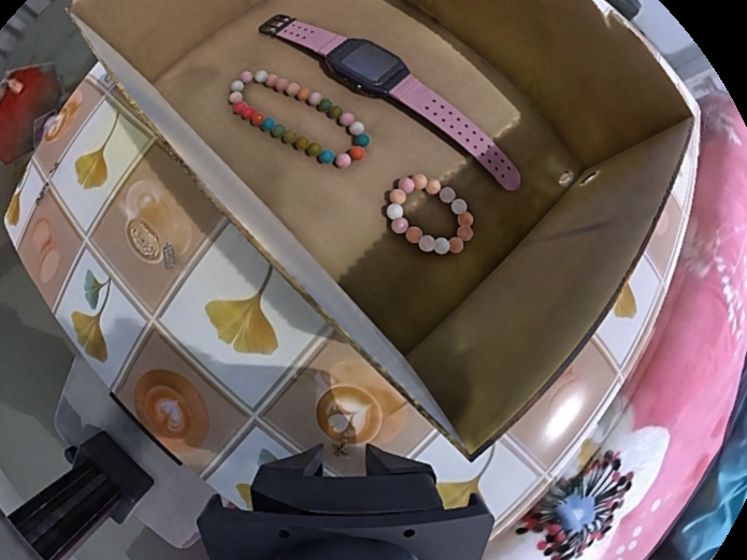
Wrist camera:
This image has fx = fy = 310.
the multicolour bead bracelet near column 274, row 81 approach depth from the gripper tips: 0.9 cm
the orange pink bead bracelet near column 462, row 219 approach depth from the gripper tips: 0.6 cm
the spot at column 274, row 54 approach depth from the gripper tips: 1.6 cm
the spot at column 309, row 215 approach depth from the gripper tips: 1.5 cm
left or right from the gripper to the multicolour bead bracelet near column 274, row 81: left
